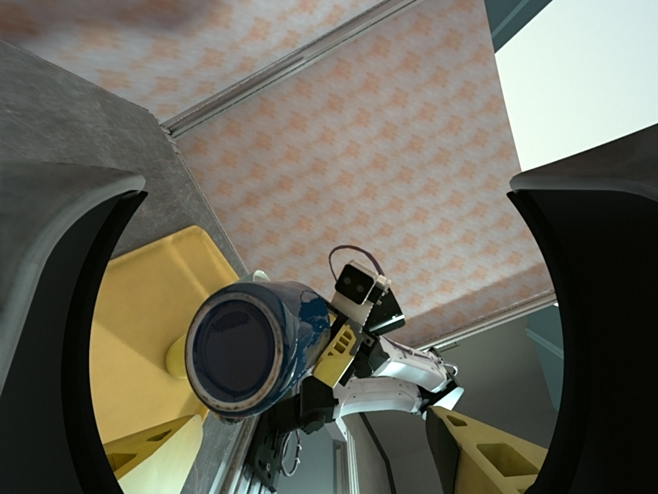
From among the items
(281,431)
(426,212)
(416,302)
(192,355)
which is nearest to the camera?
(192,355)

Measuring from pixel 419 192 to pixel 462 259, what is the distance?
28.6cm

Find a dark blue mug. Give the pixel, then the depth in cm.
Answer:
(269, 320), 12.6 cm

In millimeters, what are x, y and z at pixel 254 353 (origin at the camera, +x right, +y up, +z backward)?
(-47, -67, -128)

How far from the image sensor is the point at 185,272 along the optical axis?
0.41 meters

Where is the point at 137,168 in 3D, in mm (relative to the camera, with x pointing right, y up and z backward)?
(-391, 160, -414)

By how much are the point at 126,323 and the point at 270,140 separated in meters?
0.58

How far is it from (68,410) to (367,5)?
2.679ft

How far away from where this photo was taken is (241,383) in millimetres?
126

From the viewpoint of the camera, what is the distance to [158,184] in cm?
44.7

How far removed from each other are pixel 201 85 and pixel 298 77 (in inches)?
10.56

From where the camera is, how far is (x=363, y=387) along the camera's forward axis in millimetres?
445

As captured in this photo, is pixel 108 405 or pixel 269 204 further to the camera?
pixel 269 204

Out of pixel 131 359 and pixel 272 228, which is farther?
pixel 272 228

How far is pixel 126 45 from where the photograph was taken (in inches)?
14.39

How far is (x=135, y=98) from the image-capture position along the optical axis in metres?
0.47

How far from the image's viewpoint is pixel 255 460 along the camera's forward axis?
363 mm

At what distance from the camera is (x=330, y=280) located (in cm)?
73.0
